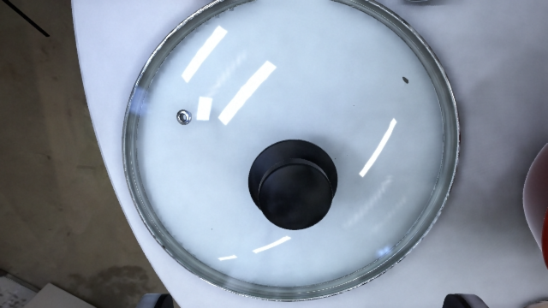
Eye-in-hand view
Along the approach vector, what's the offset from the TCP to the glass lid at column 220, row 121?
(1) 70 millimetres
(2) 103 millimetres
(2)
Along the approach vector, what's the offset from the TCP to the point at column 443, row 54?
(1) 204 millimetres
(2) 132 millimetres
(2)
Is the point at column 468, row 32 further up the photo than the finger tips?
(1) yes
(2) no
(1)
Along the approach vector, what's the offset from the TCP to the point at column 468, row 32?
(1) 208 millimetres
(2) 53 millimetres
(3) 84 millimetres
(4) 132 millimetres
(4)
